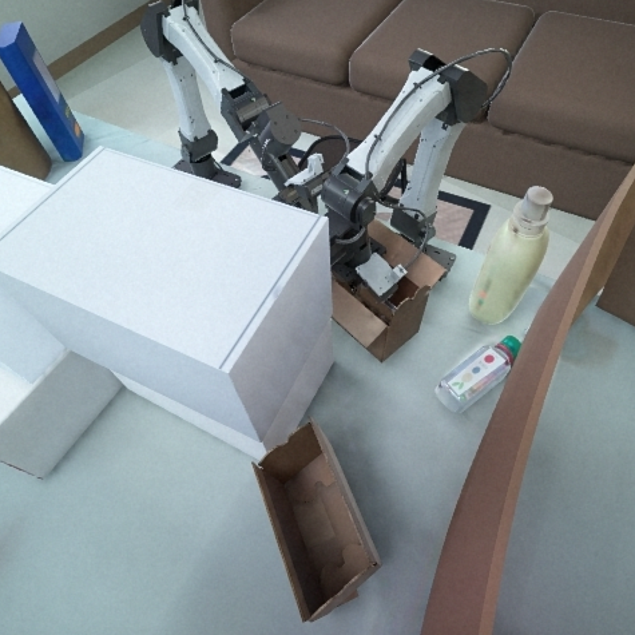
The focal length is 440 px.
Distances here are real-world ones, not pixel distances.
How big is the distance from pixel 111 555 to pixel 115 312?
49.6cm

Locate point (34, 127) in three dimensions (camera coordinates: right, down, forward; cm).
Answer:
(-90.2, -60.3, 141.6)

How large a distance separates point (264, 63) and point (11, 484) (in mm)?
1821

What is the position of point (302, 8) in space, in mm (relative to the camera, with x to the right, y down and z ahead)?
(-64, -1325, 1922)

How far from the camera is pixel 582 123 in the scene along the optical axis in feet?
4.86

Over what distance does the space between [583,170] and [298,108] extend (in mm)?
1211

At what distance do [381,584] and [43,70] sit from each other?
4.722ft

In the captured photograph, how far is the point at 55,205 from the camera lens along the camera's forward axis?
565mm

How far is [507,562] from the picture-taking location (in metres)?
0.70

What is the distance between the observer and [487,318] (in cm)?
92.0

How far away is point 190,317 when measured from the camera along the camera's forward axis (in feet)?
1.52

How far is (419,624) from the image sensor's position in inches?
26.15

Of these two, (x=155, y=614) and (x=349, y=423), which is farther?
(x=349, y=423)

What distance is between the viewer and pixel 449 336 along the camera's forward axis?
93.6cm

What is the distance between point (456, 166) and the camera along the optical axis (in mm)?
1869

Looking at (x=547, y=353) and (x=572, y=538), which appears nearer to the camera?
(x=547, y=353)

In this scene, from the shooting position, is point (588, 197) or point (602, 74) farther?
point (588, 197)

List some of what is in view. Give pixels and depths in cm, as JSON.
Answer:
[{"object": "blue box", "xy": [24, 50], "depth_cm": 109.7}, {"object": "large brown cardboard", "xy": [469, 548], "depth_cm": 33.6}, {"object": "white box", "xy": [235, 317], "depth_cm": 46.0}, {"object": "yellow detergent bottle", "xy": [500, 297], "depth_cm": 85.2}, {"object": "brown box", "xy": [309, 544], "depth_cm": 72.7}, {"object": "clear plastic bottle", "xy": [479, 365], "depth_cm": 82.4}]
